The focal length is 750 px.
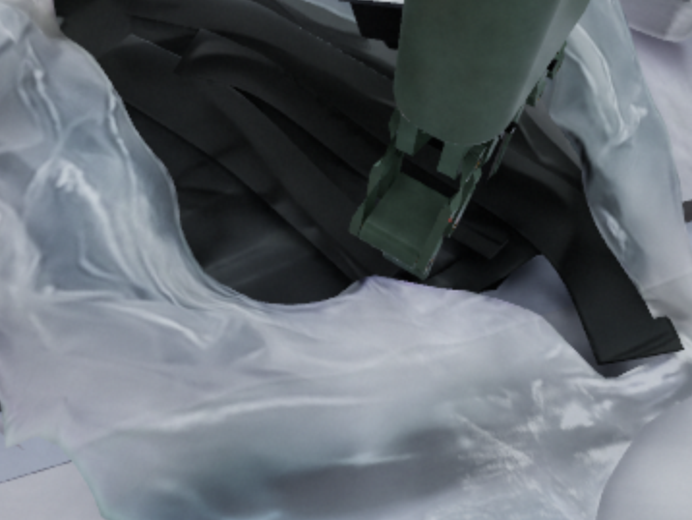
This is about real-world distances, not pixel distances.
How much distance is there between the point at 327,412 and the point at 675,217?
7.48 inches

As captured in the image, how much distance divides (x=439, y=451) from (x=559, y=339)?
0.278ft

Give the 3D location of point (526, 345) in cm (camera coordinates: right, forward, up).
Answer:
(8.5, 34.2, -4.0)

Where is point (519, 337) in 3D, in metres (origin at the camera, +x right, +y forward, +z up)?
(0.081, 0.343, -0.037)

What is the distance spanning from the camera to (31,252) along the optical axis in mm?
295

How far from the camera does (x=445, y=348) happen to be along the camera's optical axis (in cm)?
33.4

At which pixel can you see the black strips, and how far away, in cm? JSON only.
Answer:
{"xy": [285, 173], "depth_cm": 39.5}

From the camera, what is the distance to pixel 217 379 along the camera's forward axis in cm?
27.7

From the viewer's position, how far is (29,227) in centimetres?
30.3

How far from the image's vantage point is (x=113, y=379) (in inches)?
10.67

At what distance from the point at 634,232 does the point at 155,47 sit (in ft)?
0.899

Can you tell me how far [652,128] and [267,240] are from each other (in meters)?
0.197

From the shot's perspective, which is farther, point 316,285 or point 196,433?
point 316,285

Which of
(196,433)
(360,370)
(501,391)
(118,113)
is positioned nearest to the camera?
(196,433)

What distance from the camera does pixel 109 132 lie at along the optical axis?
1.139ft

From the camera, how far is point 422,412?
31.3 centimetres

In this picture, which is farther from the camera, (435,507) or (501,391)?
(501,391)

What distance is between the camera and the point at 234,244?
0.389m
